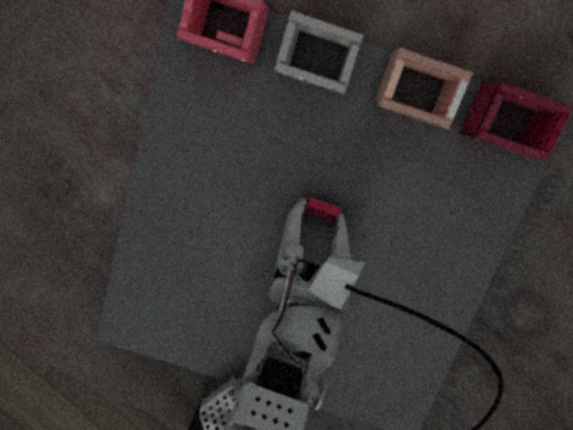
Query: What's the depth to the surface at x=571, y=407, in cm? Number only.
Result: 49
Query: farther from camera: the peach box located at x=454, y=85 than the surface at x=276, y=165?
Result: No
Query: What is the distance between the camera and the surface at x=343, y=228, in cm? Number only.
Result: 42
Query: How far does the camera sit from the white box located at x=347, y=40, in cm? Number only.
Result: 36
